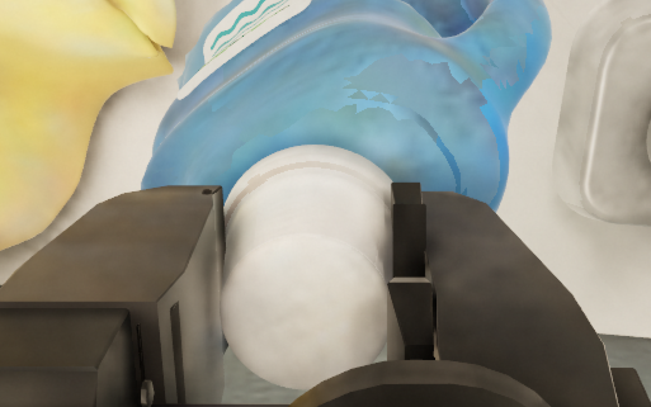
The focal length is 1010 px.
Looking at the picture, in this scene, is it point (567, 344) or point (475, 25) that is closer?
point (567, 344)

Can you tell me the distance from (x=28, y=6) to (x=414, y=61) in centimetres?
12.5

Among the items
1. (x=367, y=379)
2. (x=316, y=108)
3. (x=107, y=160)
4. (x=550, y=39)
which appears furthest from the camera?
(x=107, y=160)

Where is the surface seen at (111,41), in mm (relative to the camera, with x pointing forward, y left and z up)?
(231, 48, 37)

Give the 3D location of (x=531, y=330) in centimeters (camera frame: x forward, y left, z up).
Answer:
(8.8, -1.8, -1.1)

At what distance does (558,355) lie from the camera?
8.5cm

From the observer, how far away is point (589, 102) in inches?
9.63

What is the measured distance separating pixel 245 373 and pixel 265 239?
0.477 feet

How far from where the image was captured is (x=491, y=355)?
0.085 m

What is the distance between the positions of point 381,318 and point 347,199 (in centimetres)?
1.5

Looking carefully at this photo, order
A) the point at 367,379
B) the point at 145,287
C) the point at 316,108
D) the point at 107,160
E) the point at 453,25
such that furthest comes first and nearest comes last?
the point at 107,160 → the point at 453,25 → the point at 316,108 → the point at 145,287 → the point at 367,379

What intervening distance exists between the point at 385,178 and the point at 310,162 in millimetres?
10

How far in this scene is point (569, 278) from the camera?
27.4cm

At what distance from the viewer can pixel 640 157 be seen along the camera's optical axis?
24.7 centimetres

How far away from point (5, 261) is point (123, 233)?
186mm

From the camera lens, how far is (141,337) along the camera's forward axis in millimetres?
91

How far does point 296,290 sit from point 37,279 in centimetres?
2.7

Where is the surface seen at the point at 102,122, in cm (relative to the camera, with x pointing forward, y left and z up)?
(26.6, 5.8, 2.1)

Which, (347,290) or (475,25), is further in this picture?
(475,25)

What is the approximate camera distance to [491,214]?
0.115 m

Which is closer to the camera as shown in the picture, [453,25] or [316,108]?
[316,108]

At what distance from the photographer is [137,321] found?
90 millimetres

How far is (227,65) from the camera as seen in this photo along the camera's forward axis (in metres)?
0.161
